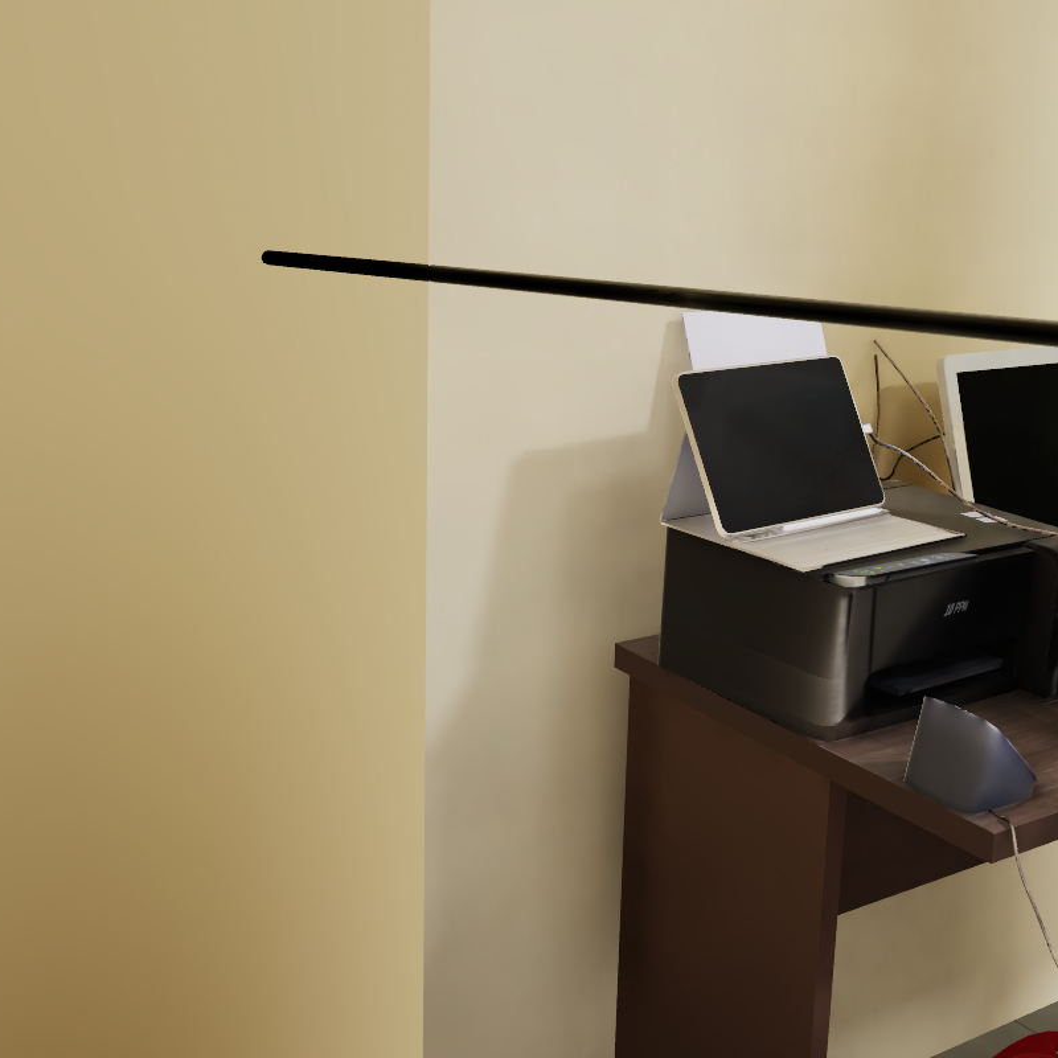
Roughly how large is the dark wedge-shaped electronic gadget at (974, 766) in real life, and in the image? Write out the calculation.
Physical span ≈ 12.3 cm
Endpoints: (914, 736), (1030, 794)
Span in pixels = √((1030 - 914)² + (794 - 736)²) = 130 px
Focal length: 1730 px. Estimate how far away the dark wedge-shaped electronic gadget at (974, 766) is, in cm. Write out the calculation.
Distance from the camera = focal length × physical span / span in pixels = 1730 × 12.3 / 130 = 163.7 cm
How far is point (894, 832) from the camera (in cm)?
233.4
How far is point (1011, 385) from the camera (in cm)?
226.4
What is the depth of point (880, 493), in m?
1.97
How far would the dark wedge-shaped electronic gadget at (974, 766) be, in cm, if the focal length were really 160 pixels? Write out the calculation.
Distance from the camera = focal length × physical span / span in pixels = 160 × 12.3 / 130 = 15.1 cm
